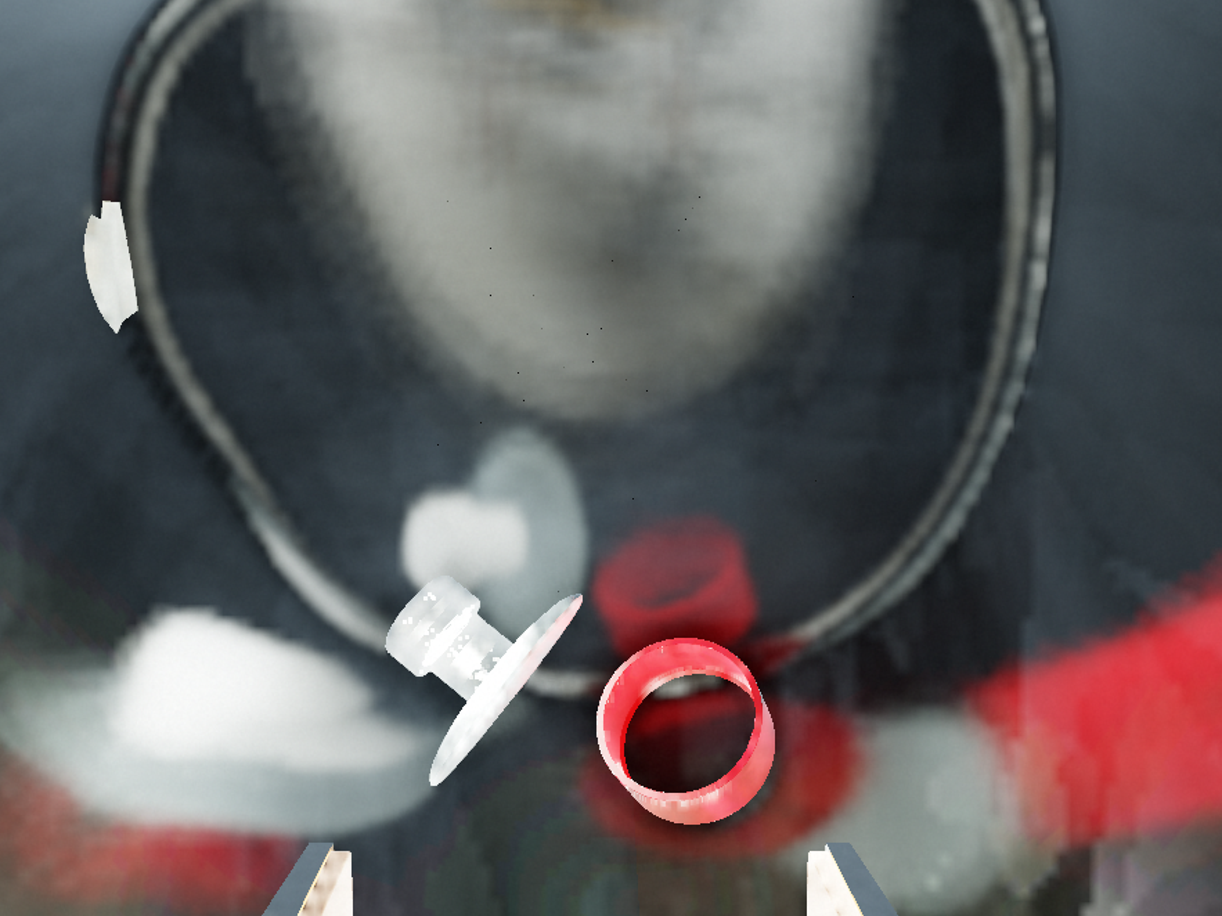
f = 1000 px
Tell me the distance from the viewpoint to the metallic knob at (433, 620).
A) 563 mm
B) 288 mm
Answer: B)
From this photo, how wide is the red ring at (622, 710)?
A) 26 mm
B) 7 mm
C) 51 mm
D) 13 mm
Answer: C)
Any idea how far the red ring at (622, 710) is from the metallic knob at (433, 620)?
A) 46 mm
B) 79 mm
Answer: B)
